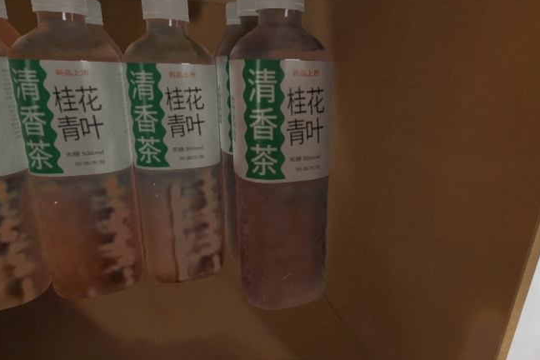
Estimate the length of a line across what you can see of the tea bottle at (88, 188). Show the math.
Actual size ≈ 18.3 cm
Endpoints: (53, 11), (110, 293)
Size in the image = √((110 − 53)² + (293 − 11)²) = 288 px
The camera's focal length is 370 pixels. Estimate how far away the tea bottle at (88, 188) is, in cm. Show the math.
Depth = focal length × actual size ÷ size in the image = 370 × 18.3 ÷ 288 = 23.5 cm
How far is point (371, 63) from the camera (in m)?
0.18
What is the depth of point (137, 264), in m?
0.27
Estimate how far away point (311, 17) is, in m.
0.26
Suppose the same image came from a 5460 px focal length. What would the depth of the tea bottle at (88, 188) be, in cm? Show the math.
Depth = focal length × actual size ÷ size in the image = 5460 × 18.3 ÷ 288 = 346.9 cm
